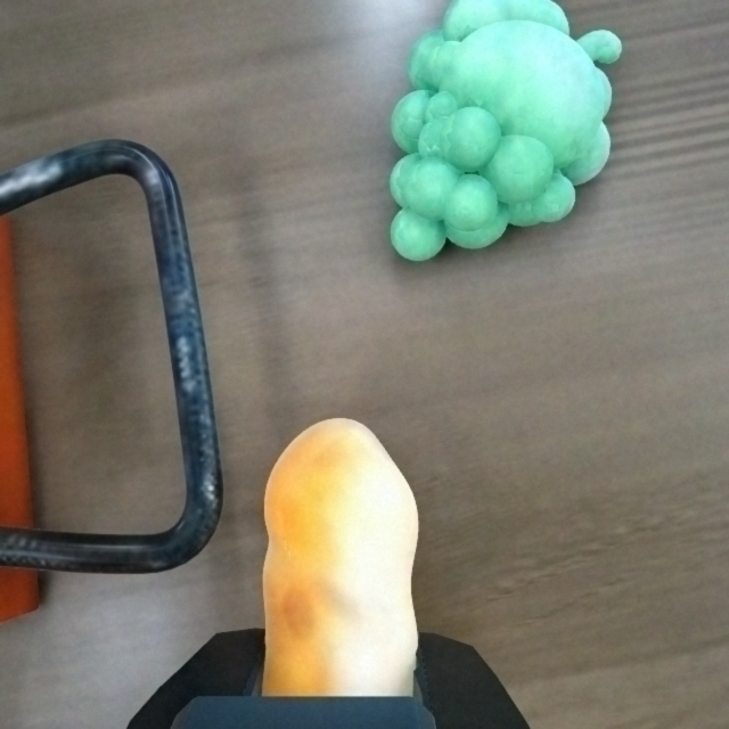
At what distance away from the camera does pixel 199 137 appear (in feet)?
0.666

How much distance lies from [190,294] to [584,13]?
152 millimetres

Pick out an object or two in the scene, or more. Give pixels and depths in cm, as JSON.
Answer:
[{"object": "green toy grapes", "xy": [519, 76], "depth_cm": 16.0}, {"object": "elongated toy food", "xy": [343, 629], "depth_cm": 12.1}]

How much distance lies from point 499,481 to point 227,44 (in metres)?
0.157

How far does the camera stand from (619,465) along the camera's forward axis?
180mm

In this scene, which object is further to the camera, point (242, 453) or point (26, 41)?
point (26, 41)

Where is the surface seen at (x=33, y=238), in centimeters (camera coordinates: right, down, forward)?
(-9.9, -3.8, 19.9)

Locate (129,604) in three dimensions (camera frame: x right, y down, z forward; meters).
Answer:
(-0.063, 0.064, 0.178)

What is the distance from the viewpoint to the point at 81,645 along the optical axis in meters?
0.176

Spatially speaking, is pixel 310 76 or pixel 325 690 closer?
pixel 325 690

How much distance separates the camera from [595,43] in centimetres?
17.6

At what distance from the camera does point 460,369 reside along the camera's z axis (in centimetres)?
18.7

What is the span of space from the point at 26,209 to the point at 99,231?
0.95 inches

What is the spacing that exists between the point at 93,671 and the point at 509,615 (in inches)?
4.34

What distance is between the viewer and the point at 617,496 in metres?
0.179

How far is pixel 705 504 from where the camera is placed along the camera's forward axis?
17.8 centimetres

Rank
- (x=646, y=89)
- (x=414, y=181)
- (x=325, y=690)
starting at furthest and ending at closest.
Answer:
(x=646, y=89) > (x=414, y=181) > (x=325, y=690)

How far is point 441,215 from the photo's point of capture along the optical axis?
0.174 metres
